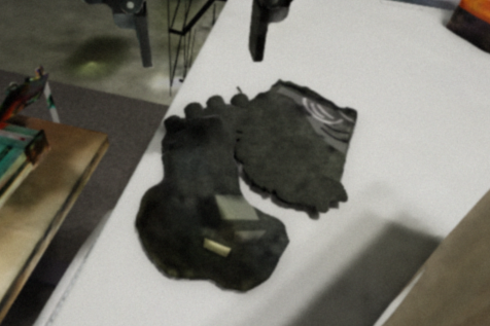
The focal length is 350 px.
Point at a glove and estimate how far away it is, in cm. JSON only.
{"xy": [278, 161], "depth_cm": 31.3}
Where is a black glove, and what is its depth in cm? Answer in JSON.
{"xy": [203, 194], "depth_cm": 27.9}
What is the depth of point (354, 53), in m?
0.49
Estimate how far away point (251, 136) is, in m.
0.34
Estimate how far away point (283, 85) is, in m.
0.40
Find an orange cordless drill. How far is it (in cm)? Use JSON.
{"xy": [477, 15], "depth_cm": 52.3}
